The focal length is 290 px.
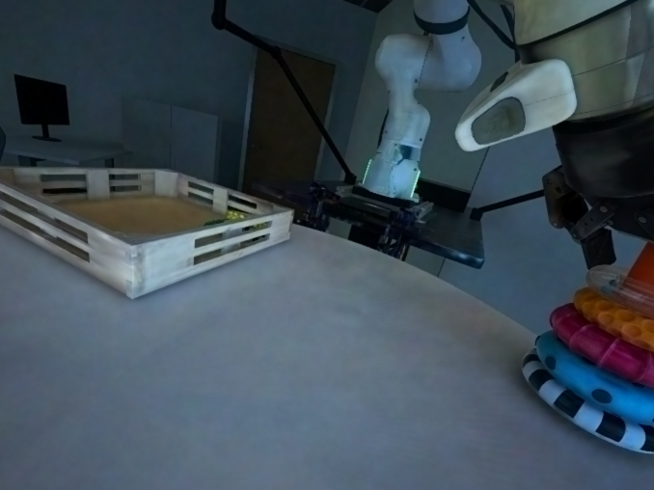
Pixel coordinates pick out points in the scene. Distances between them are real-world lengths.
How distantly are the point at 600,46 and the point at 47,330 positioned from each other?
14.69 inches

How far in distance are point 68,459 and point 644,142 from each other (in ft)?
1.098

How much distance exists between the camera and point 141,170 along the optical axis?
536 mm

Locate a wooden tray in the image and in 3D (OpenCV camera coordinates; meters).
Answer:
(142, 261), at (-0.168, 0.016, 0.261)

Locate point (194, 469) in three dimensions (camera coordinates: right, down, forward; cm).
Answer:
(-6.9, 11.8, 14.6)

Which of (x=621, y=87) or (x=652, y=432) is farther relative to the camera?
(x=652, y=432)

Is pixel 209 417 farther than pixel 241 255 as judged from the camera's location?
No

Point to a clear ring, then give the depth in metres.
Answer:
(627,297), 0.214 metres

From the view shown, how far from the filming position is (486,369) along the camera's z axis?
282mm

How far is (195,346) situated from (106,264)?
0.417 ft

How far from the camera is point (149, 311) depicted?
254mm

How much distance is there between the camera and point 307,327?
283mm

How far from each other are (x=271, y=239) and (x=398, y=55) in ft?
1.916

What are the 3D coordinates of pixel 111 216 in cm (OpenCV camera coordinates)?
(-31.8, -4.1, 42.5)

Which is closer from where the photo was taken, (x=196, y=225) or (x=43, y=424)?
(x=43, y=424)

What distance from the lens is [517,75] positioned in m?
0.176

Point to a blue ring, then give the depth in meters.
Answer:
(608, 394), 0.214 meters

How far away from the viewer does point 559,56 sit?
153 mm

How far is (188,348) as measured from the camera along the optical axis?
0.731 feet

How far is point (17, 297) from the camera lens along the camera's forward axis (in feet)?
0.768
